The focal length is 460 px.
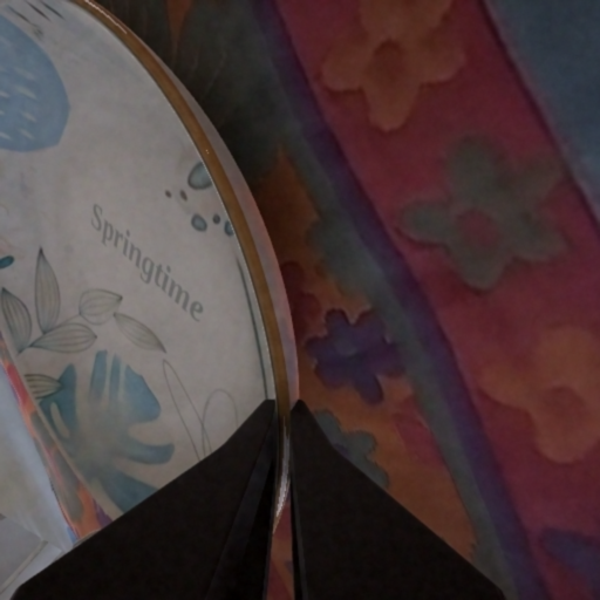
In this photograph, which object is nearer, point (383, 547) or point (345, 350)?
point (383, 547)

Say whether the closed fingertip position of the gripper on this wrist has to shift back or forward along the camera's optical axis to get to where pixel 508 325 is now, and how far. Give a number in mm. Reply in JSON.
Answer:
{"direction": "back", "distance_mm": 27}

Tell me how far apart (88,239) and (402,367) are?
0.149m

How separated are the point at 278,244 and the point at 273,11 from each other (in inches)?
2.22

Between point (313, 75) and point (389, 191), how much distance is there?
0.105 feet

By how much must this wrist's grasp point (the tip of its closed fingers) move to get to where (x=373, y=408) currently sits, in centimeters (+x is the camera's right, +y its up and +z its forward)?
(2.4, 0.1, 0.7)

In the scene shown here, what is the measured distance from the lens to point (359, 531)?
5.5 cm

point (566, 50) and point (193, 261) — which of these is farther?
point (193, 261)

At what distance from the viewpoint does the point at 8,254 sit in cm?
22.9

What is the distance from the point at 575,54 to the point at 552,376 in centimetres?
5.6

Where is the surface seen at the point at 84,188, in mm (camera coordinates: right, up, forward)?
(-87, 45, 188)

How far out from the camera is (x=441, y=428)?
0.370ft

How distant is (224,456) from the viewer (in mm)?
78

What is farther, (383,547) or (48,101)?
(48,101)

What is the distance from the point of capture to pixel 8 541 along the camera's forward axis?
2.657 ft

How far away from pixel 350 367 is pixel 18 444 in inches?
20.30

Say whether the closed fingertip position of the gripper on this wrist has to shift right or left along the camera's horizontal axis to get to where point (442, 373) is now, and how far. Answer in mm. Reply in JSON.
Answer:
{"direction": "right", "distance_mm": 37}

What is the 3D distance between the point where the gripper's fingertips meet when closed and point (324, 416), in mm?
25

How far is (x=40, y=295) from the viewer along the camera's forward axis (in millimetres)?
236

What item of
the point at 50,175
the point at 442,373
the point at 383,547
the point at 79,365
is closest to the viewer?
the point at 383,547

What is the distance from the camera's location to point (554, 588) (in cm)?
10.3

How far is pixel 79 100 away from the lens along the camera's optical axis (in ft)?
0.546

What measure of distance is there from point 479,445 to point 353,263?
52 millimetres

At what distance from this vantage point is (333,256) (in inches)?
4.66

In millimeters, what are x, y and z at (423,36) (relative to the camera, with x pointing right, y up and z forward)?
(23, 49, 86)

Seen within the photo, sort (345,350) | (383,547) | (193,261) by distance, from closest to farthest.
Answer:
1. (383,547)
2. (345,350)
3. (193,261)

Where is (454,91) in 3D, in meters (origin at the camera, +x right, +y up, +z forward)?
(0.028, 0.038, 0.085)
